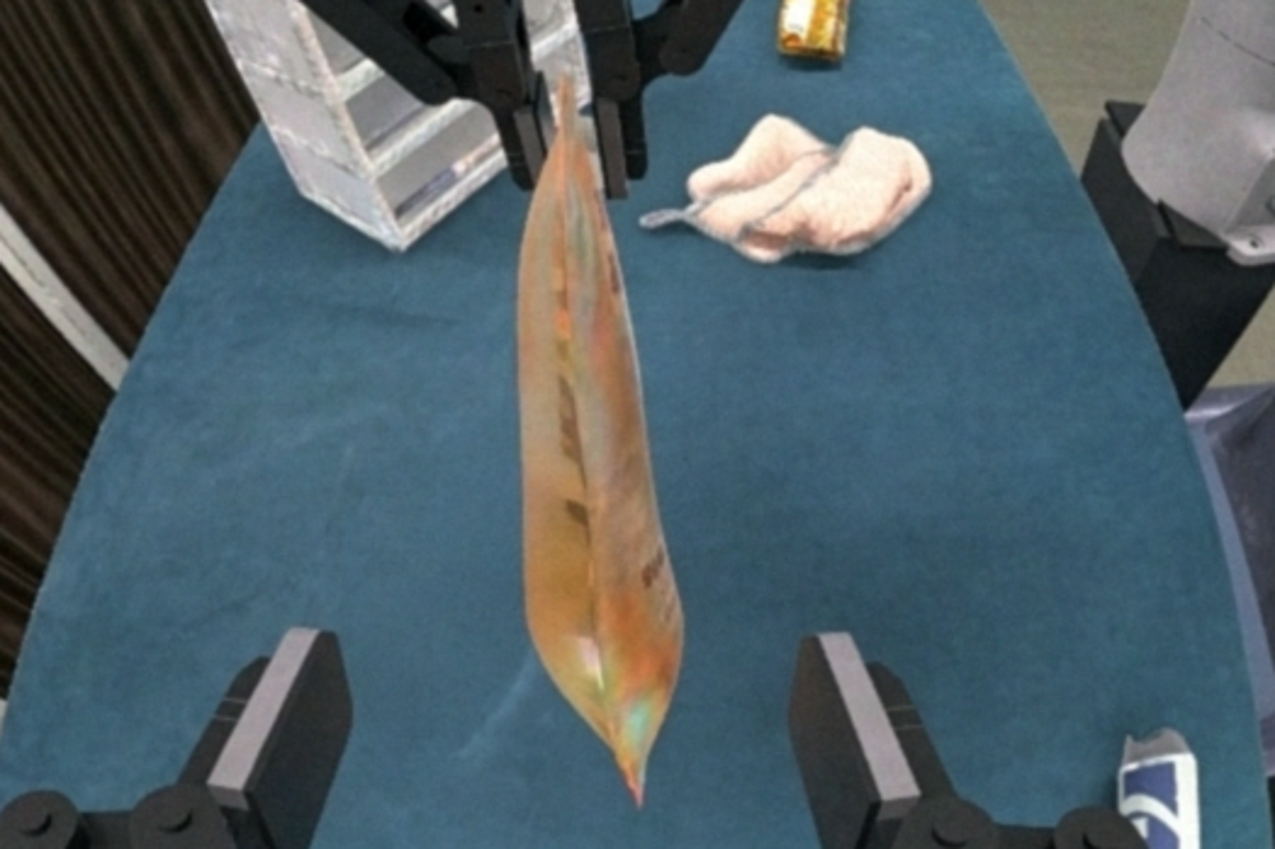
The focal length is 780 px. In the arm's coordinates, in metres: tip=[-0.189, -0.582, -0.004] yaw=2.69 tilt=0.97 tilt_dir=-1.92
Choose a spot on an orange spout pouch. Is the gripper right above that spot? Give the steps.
Orange spout pouch: pixel (602, 626)
Where the gripper would land: (612, 735)
Gap right in the picture ≈ -0.001 m
Gap up in the picture ≈ 0.024 m
Picture right, in the arm's axes = (cos(yaw), sin(yaw)) = (cos(2.69), sin(2.69)) = (-0.900, 0.436)
Picture up, in the arm's axes = (-sin(yaw), cos(yaw)) = (-0.436, -0.900)
Move = gap right × picture right + gap up × picture up = -0.001 × (-0.900, 0.436) + 0.024 × (-0.436, -0.900) = (-0.010, -0.022) m
New position = tip + move = (-0.189, -0.582) + (-0.010, -0.022) = (-0.199, -0.604) m
Length of the move = √((-0.010)² + (-0.022)²) = 0.024 m
Lined up (within 0.02 m)? 0.024 ≥ 0.02, so no
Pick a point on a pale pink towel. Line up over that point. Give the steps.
Pale pink towel: pixel (860, 193)
Where the gripper would land: (612, 735)
Gap right in the picture ≈ 0.142 m
Gap up in the picture ≈ 0.332 m
Picture right, in the arm's axes = (cos(yaw), sin(yaw)) = (cos(2.69), sin(2.69)) = (-0.900, 0.436)
Picture up, in the arm's axes = (-sin(yaw), cos(yaw)) = (-0.436, -0.900)
Move = gap right × picture right + gap up × picture up = 0.142 × (-0.900, 0.436) + 0.332 × (-0.436, -0.900) = (-0.273, -0.237) m
New position = tip + move = (-0.189, -0.582) + (-0.273, -0.237) = (-0.462, -0.819) m
Length of the move = √((-0.273)² + (-0.237)²) = 0.362 m
Lined up before moving (within 0.02 m)? 0.362 ≥ 0.02, so no
